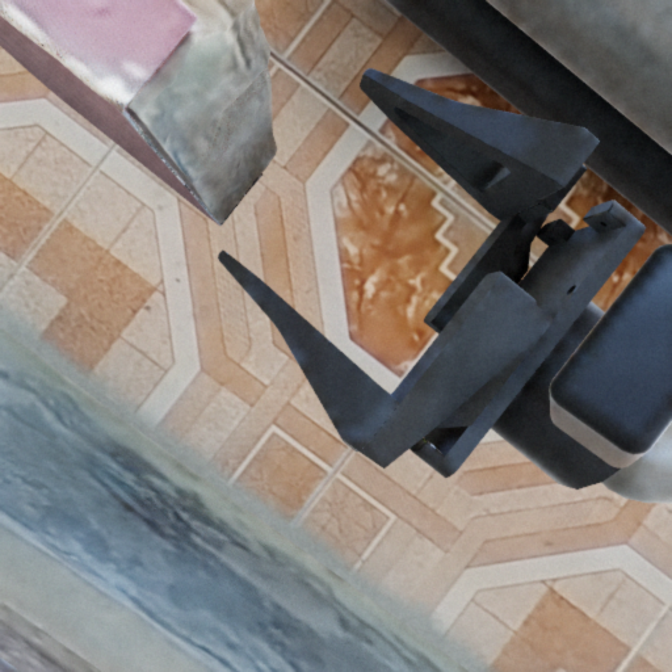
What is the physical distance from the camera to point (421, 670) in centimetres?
49.2

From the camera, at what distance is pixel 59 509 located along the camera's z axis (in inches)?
13.82

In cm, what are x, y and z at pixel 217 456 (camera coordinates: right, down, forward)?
(-9.6, 9.7, 54.7)

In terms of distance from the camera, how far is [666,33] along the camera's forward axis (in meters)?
0.372

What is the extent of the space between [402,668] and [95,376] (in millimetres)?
319

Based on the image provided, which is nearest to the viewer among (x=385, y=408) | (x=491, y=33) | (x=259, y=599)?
(x=385, y=408)

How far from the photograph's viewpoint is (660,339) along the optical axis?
13.4 cm

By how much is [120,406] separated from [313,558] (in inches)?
7.85

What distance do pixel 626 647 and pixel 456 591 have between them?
157 mm

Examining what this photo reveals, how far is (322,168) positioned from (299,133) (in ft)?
0.109

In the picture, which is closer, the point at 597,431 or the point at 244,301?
the point at 597,431

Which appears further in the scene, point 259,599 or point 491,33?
point 491,33

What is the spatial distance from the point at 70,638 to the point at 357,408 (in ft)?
0.674

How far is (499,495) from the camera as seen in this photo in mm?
563

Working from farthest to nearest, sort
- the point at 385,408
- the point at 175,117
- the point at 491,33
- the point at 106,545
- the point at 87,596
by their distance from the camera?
the point at 491,33 > the point at 106,545 > the point at 87,596 > the point at 385,408 > the point at 175,117

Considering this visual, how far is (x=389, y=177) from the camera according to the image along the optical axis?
54.8 cm

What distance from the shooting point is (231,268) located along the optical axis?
8.81 inches

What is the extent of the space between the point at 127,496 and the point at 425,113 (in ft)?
1.012

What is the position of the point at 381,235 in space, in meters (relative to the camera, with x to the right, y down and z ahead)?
(0.037, -0.082, 0.550)

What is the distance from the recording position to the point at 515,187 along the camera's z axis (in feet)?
0.754

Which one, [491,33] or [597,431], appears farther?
[491,33]

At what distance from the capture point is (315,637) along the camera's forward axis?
1.382ft

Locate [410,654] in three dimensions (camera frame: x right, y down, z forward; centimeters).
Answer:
(5.6, 23.8, 50.4)
